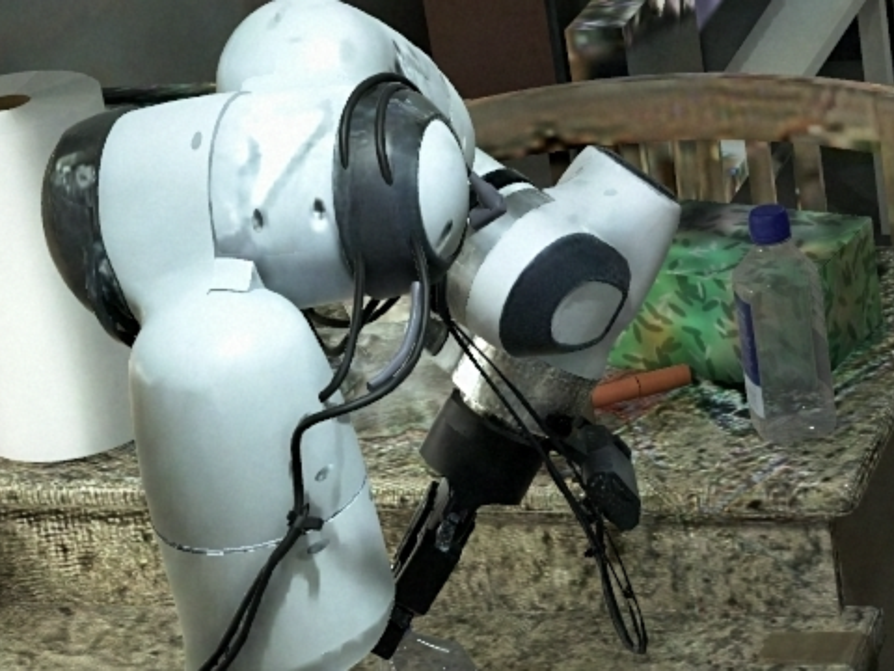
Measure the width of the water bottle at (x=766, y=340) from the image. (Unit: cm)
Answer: around 7 cm
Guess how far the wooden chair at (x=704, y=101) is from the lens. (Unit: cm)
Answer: around 309 cm
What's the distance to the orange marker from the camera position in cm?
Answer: around 264 cm
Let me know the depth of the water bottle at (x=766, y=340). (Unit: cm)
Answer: around 249 cm
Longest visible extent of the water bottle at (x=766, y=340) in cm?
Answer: around 16 cm
